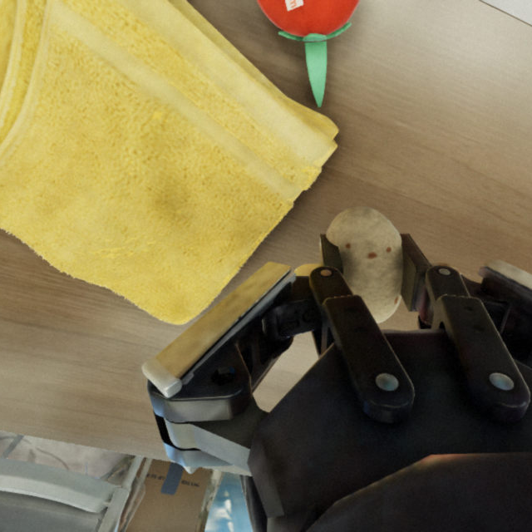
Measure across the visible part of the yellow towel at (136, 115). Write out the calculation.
Physical size ~ 16.9 cm
Edges: (46, 260), (200, 14)
Size in pixels = sqrt((200 - 46)**2 + (260 - 14)**2) = 290 px
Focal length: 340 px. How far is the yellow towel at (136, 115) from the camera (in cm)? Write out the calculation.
Distance = focal length * physical size / size in pixels = 340 * 16.9 / 290 = 19.8 cm
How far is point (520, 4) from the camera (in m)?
0.747
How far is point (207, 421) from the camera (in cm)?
7.9
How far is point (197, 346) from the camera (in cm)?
8.3
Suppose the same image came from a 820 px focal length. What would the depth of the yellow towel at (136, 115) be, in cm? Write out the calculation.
Distance = focal length * physical size / size in pixels = 820 * 16.9 / 290 = 47.8 cm
